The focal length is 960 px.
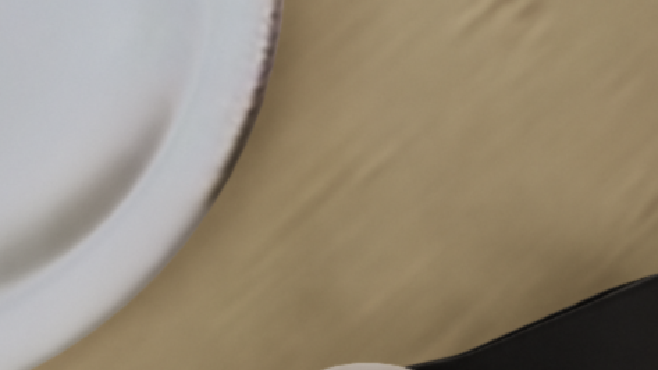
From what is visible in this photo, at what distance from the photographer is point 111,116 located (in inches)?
10.20

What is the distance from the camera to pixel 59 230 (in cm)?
24.8

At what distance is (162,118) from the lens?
24.7cm

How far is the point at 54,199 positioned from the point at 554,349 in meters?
0.141

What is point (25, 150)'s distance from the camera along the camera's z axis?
260 mm

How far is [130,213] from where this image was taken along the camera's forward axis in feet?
0.673

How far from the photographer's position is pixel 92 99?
10.27 inches

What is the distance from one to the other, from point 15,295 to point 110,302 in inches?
0.95

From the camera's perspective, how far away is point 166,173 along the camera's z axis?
20.5 cm

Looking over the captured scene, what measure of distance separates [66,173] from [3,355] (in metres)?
0.070

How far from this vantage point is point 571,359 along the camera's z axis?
175 mm

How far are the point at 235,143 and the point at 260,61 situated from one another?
0.061ft

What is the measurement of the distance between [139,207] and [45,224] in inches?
2.29

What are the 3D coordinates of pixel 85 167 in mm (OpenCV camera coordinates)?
(-64, -5, 256)

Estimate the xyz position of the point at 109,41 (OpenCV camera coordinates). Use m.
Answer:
(-0.060, -0.039, 0.263)

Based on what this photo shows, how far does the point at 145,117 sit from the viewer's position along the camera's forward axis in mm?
254

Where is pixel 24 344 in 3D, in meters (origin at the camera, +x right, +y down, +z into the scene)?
(-0.063, 0.033, 0.199)

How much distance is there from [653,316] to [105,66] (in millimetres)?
161
